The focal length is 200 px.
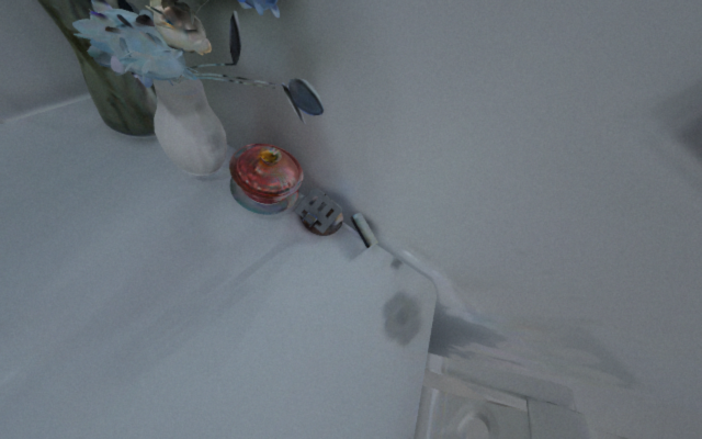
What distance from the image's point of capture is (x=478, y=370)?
390mm

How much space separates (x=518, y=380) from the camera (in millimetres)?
344

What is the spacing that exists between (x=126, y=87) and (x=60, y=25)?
7.3cm

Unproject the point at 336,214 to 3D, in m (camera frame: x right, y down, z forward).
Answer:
(-0.027, -0.009, 0.375)

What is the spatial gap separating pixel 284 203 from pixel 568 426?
55.1 cm

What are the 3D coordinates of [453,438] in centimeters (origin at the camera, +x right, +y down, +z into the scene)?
(18.0, 38.5, 35.8)

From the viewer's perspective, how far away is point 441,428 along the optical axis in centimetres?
37.6

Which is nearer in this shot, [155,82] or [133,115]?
[155,82]

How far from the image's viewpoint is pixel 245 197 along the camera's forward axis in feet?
1.273

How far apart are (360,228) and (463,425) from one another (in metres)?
0.401

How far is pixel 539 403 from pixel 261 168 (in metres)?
0.564

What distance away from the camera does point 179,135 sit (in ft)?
0.956

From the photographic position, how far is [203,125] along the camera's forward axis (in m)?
0.299

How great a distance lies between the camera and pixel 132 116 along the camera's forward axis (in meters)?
0.337

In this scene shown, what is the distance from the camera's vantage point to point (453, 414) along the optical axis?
14.94 inches

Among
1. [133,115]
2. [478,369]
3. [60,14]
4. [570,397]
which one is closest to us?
[60,14]

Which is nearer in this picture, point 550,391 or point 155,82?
point 155,82
